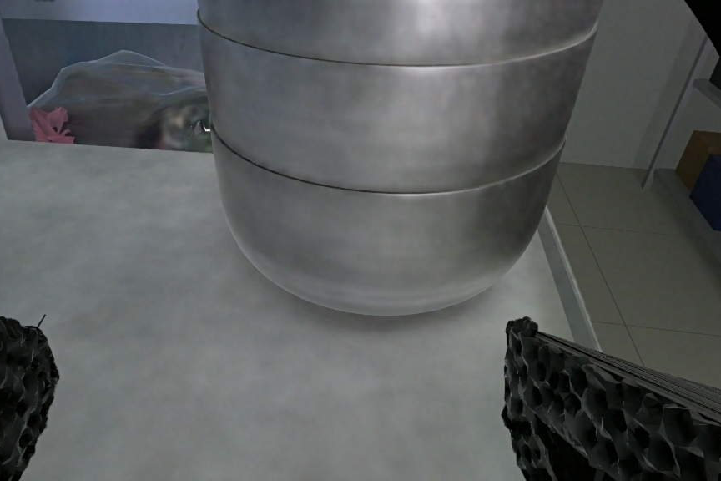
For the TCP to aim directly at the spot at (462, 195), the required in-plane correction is 5.1 centimeters to the right and 1.1 centimeters up.
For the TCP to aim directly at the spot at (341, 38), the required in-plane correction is 1.4 centimeters to the right and 5.4 centimeters up.
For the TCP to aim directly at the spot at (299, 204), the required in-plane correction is 0.3 centimeters to the right and 0.5 centimeters up.
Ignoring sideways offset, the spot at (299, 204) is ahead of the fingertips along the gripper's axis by 7.1 centimeters.
